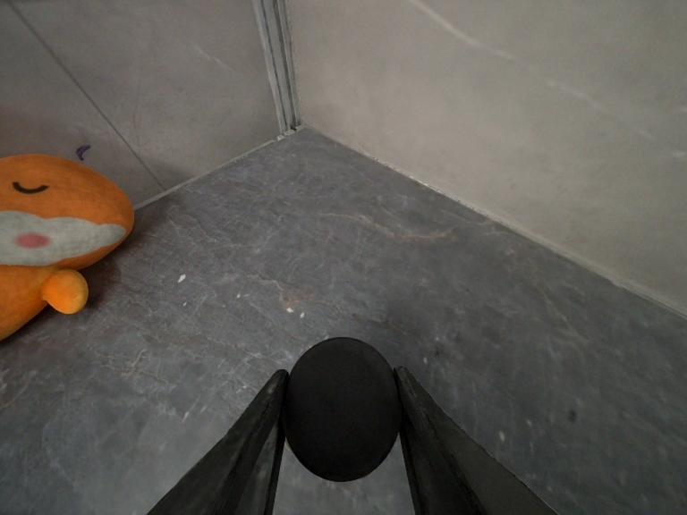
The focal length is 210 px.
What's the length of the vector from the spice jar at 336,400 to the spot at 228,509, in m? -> 0.041m
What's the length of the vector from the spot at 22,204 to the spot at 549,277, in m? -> 0.518m
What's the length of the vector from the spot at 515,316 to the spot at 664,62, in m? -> 0.227m
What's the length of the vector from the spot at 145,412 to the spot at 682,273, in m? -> 0.535m
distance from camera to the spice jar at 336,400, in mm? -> 79mm
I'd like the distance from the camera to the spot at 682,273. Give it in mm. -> 222mm
